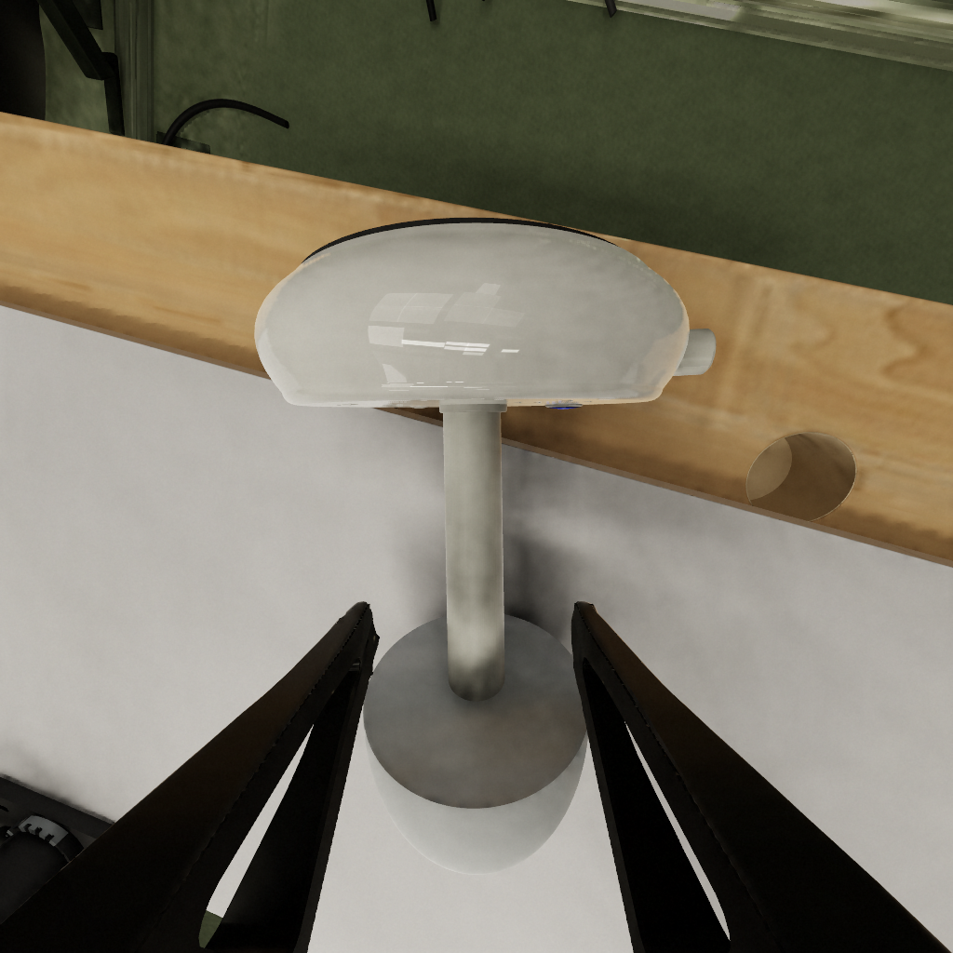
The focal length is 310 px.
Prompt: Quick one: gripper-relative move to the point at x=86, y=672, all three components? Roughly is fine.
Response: 30 centimetres to the left, 17 centimetres down and 7 centimetres forward

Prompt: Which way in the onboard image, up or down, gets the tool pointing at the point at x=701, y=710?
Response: down

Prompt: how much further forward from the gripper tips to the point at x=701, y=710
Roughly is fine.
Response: 2 centimetres

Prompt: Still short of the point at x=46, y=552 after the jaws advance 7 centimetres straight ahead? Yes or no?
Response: yes

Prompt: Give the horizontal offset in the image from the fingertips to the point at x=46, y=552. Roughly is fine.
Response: 30 centimetres to the left

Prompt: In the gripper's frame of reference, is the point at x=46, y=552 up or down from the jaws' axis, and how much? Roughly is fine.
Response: 7 centimetres down

